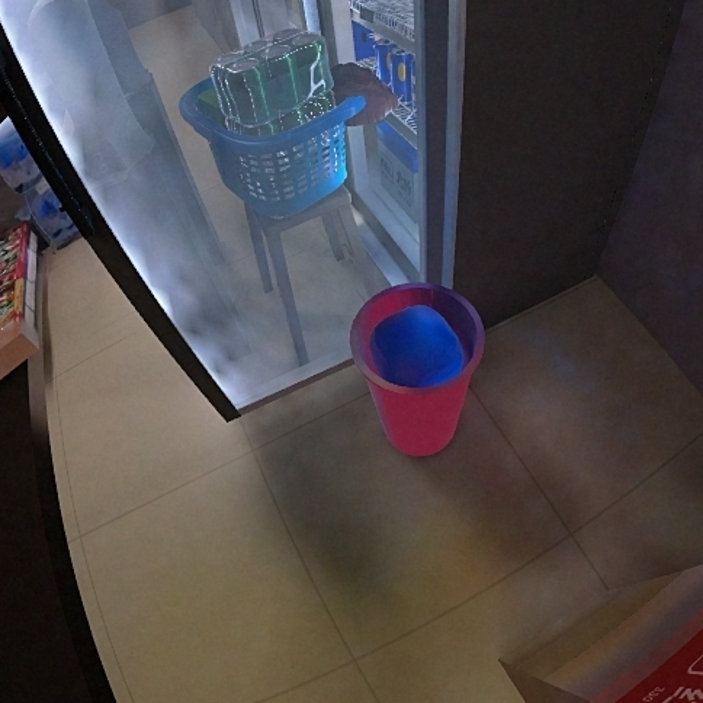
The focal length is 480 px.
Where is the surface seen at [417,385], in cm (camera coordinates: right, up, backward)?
(12.4, -6.4, -89.9)

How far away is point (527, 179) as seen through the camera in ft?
3.041

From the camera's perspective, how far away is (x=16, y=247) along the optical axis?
1658mm

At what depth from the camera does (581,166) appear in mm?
960

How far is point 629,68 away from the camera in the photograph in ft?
2.498

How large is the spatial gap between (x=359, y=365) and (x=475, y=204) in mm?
403

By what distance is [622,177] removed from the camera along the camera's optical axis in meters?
1.059

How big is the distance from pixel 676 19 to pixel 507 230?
2.097 feet

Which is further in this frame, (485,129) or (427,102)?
(485,129)

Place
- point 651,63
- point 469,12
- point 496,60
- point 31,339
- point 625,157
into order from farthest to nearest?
point 31,339 → point 625,157 → point 651,63 → point 496,60 → point 469,12

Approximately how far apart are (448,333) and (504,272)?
0.363 meters

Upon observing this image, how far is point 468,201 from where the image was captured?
909 millimetres

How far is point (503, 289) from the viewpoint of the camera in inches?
48.61

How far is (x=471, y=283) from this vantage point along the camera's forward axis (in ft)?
3.759

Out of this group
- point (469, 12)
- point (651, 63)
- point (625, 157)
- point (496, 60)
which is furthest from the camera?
point (625, 157)

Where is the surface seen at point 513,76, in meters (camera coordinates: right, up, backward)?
(0.262, 0.475, -0.698)

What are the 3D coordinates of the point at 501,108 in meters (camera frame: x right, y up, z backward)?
(0.253, 0.434, -0.748)

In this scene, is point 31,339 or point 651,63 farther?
point 31,339

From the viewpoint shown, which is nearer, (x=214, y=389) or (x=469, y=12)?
(x=469, y=12)

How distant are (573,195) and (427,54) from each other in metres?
0.594

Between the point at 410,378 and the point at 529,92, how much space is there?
577 millimetres

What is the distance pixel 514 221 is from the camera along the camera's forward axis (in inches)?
40.29

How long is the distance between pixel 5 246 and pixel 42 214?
218 millimetres
